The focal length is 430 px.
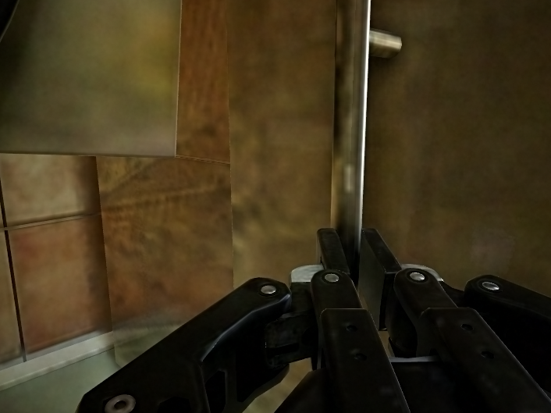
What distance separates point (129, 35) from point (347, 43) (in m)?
0.071

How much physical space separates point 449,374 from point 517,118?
9.0 centimetres

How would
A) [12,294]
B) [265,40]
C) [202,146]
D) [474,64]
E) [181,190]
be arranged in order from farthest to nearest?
[12,294]
[181,190]
[202,146]
[265,40]
[474,64]

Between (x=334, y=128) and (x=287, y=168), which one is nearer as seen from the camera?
(x=334, y=128)

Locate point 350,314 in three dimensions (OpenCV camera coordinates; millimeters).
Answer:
(17, 24, 96)

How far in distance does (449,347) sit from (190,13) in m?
0.482

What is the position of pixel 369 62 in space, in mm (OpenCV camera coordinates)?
(38, -59, 173)

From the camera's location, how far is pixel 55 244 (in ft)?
2.768

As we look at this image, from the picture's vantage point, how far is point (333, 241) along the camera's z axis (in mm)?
149

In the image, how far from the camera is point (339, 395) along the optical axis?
0.074 m

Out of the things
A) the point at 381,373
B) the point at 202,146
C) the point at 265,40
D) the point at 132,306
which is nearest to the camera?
the point at 381,373

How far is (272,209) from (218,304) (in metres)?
0.126

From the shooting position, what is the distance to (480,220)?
15.0 centimetres

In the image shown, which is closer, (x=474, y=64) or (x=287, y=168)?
(x=474, y=64)

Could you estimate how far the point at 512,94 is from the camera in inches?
5.36

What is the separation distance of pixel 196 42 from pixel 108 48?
406 mm

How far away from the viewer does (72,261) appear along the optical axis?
0.870m

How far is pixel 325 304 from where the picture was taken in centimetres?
10.7

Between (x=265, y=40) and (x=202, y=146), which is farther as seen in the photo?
(x=202, y=146)

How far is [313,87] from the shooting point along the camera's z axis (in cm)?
19.6

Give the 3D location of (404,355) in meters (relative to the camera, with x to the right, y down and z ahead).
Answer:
(0.037, 0.043, 0.123)

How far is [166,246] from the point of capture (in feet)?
2.002

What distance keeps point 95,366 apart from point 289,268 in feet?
2.517
